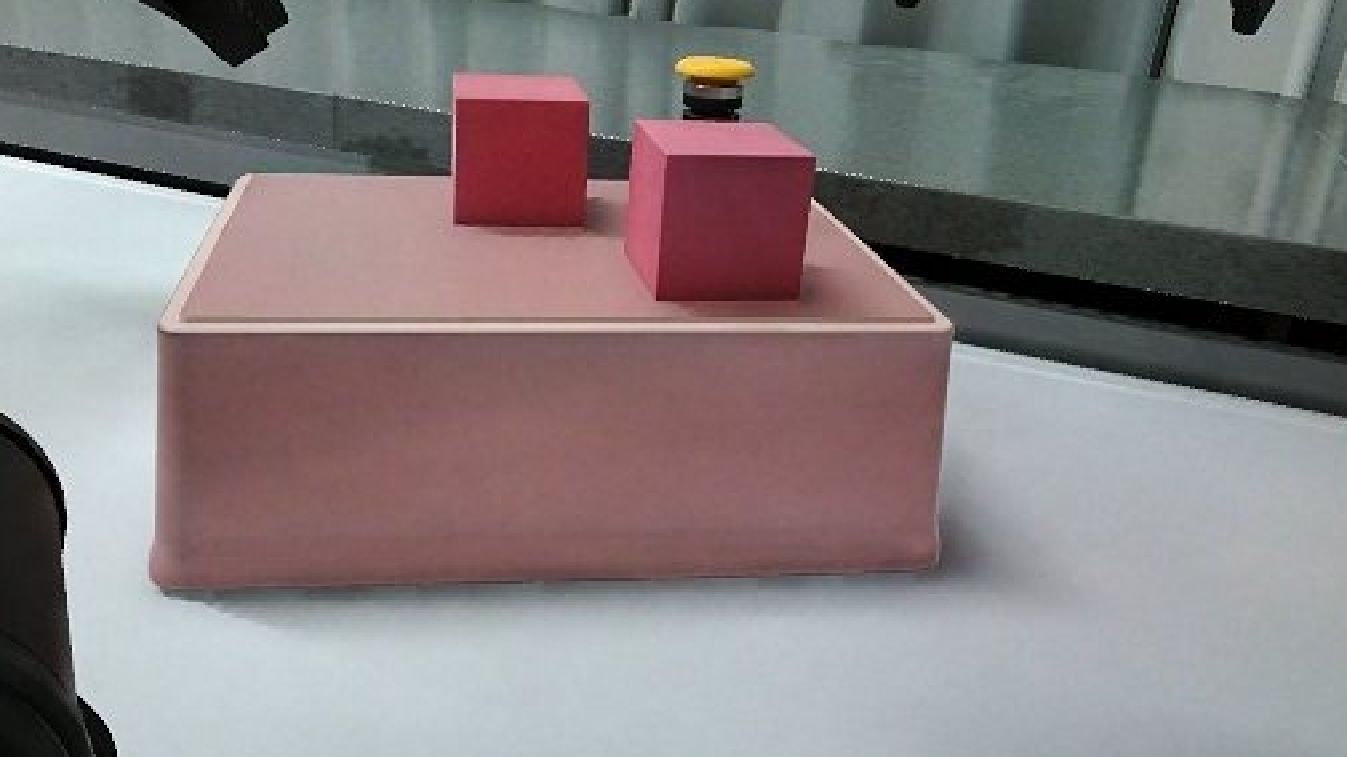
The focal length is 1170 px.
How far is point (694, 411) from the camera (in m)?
0.44
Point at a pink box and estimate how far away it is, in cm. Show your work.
Pixel: (348, 411)
Endpoints: (158, 382), (948, 382)
Span in pixels = 948 - 158 = 790 px
Actual span: about 29.4 cm
Distance = focal length * actual span / span in pixels = 1170 * 29.4 / 790 = 43.5 cm
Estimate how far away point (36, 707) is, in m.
0.16
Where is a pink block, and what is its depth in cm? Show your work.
Pixel: (513, 177)
Endpoints: (453, 149), (589, 149)
Span in pixels = 589 - 453 = 136 px
Actual span: about 6.1 cm
Distance = focal length * actual span / span in pixels = 1170 * 6.1 / 136 = 52.5 cm
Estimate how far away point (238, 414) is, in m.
0.42
